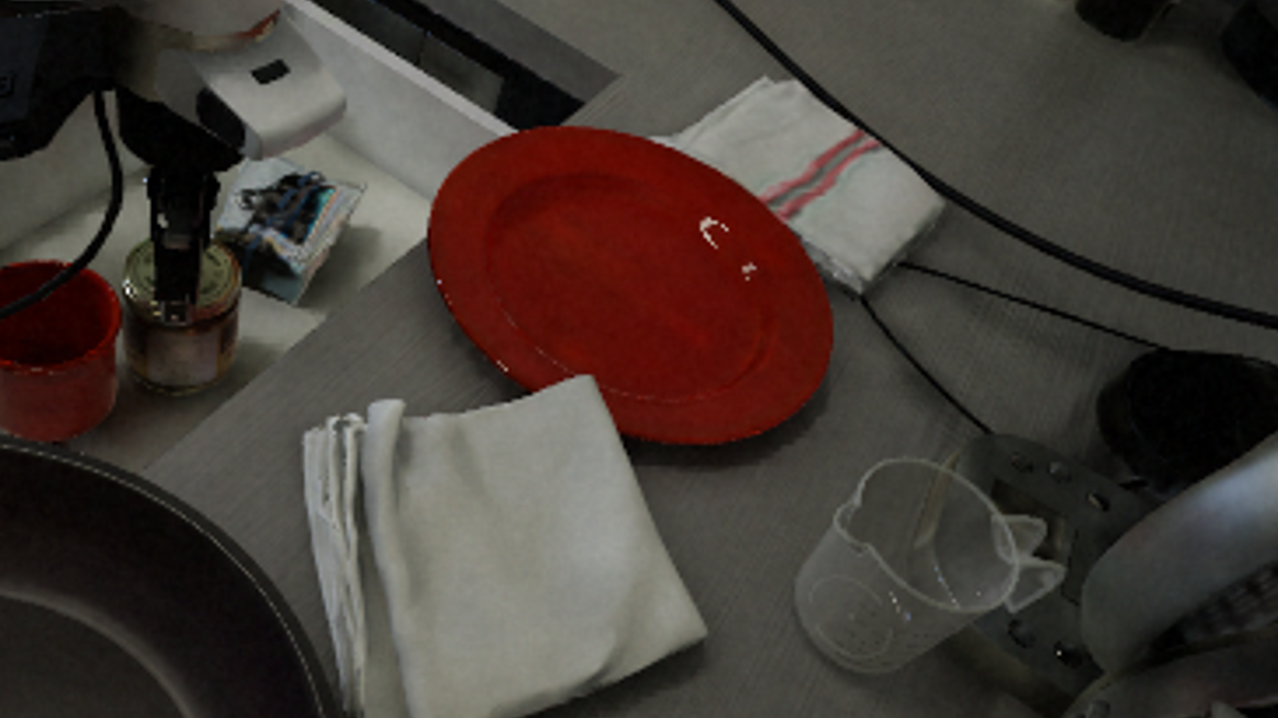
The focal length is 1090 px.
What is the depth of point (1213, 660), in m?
0.435
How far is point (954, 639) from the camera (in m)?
0.564
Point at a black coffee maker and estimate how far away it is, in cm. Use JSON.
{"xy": [1265, 61], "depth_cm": 112.2}
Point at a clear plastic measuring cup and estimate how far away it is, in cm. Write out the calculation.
Location: (922, 520)
Edge pixels: (796, 609), (1001, 512)
Size in the image = sqrt((1001 - 796)^2 + (609 - 512)^2) = 227 px
True size ≈ 10.8 cm
Distance from the camera = focal length * true size / size in the image = 1090 * 10.8 / 227 = 51.9 cm
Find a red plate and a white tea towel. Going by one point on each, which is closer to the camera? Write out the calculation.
Red plate: at (582, 211), depth ≈ 71.2 cm
White tea towel: at (551, 555), depth ≈ 50.0 cm
Comparison: 50.0 < 71.2
Closer to the camera: white tea towel
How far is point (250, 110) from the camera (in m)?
0.536
